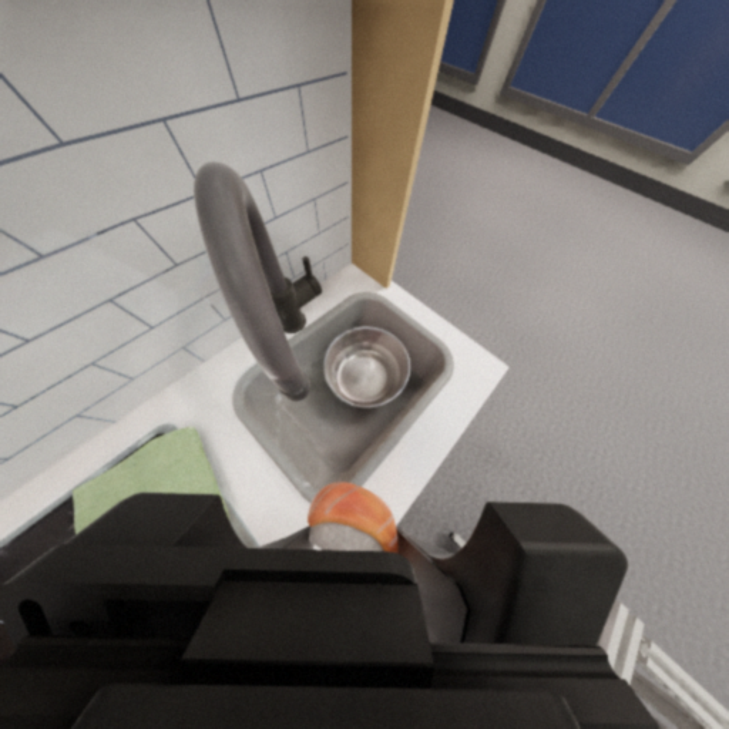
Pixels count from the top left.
Compute the depth of the spot at pixel column 296, row 490 in camera coordinates.
8.3 inches.
How do the spot at pixel column 137, row 348 and the spot at pixel column 135, row 231 compare, which is closer to the camera?
The spot at pixel column 135, row 231.
How far from the camera would you say the spot at pixel column 443, row 393 is?
10.3 inches.
How far apart, point to point, are the spot at pixel column 137, row 348 and the spot at pixel column 443, row 393?
12.5 inches.
Distance between the spot at pixel column 296, row 490 and the spot at pixel column 135, row 231 please
9.6 inches.
Judging from the image, how far is the spot at pixel column 135, row 363 from the spot at pixel column 621, row 453?
58.8 inches.
